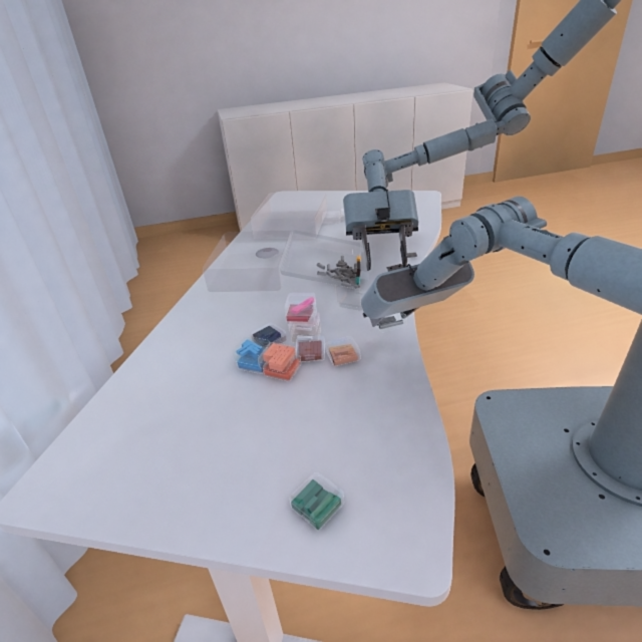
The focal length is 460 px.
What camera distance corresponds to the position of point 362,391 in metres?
0.757

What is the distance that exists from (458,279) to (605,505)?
671 millimetres

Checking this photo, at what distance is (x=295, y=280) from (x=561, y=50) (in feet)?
2.472

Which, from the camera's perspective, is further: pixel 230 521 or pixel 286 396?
pixel 286 396

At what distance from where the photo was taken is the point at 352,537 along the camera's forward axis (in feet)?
1.804

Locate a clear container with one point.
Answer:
(353, 297)

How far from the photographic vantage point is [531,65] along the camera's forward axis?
3.383 feet

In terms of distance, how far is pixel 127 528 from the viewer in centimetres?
58.1

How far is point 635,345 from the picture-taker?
0.897 meters

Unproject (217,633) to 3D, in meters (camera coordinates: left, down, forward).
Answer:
(0.250, 0.753, 1.101)

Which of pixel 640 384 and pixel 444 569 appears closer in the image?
pixel 444 569

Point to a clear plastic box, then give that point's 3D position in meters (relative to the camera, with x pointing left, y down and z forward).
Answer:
(300, 256), at (0.050, -0.156, 1.101)

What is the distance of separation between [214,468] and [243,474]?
4.5 centimetres

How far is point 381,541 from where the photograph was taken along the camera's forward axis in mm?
543

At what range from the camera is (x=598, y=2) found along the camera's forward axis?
2.947ft

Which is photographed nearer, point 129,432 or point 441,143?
point 129,432

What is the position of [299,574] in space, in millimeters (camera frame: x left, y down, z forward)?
(24, 287, 518)

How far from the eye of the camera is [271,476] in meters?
0.630

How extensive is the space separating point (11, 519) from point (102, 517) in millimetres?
124
